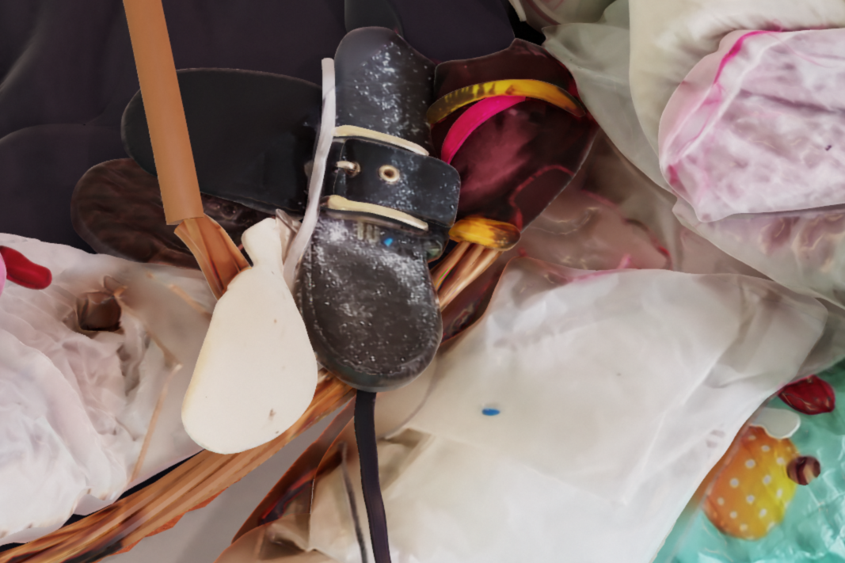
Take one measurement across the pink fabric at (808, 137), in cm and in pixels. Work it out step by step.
Real span ≈ 8.1 cm
Edge pixels: (801, 31), (813, 207)
Span in the image = sqrt((813 - 801)^2 + (207 - 31)^2) = 176 px
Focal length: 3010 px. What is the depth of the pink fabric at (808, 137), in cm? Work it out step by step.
Distance from the camera = focal length * real span / span in the image = 3010 * 8.1 / 176 = 138.5 cm
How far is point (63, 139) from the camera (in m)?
1.502
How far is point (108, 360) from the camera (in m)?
1.342
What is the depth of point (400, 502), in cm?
139.7
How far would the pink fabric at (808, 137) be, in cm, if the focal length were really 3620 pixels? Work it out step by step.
Distance from the camera = focal length * real span / span in the image = 3620 * 8.1 / 176 = 166.6 cm
